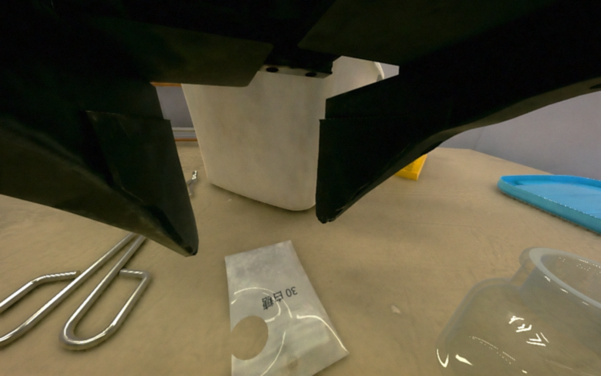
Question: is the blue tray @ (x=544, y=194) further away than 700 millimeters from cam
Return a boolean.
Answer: False

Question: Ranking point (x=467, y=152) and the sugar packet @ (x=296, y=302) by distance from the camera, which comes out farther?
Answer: point (x=467, y=152)

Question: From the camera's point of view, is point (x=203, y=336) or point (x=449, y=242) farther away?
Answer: point (x=449, y=242)

